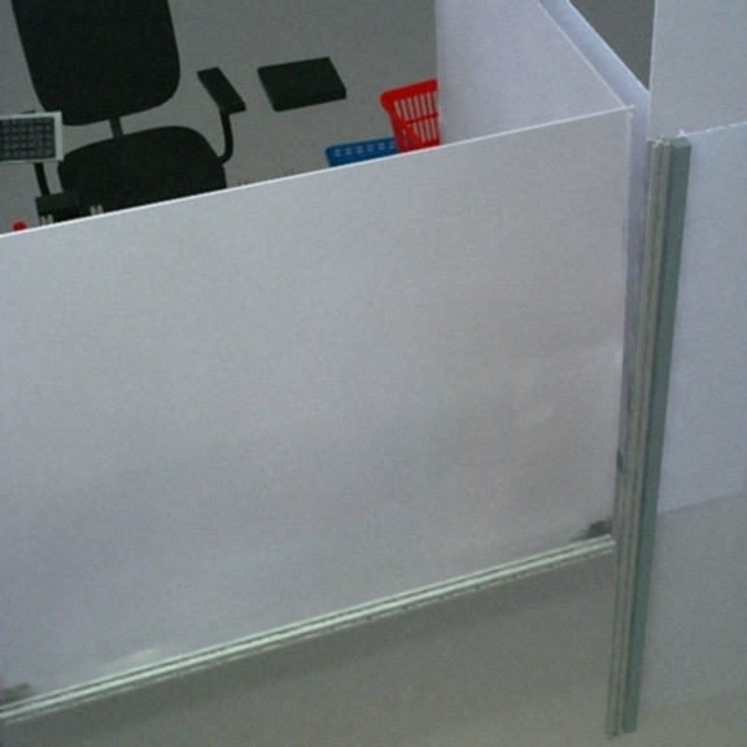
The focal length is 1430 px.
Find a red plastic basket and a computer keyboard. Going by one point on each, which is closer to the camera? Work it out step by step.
Red plastic basket: pixel (385, 96), depth ~ 382.9 cm
Computer keyboard: pixel (27, 134), depth ~ 331.3 cm
Comparison: 331.3 < 382.9
Closer: computer keyboard
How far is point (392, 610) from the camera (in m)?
2.828
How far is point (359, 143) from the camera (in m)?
4.047
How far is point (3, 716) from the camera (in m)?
2.632
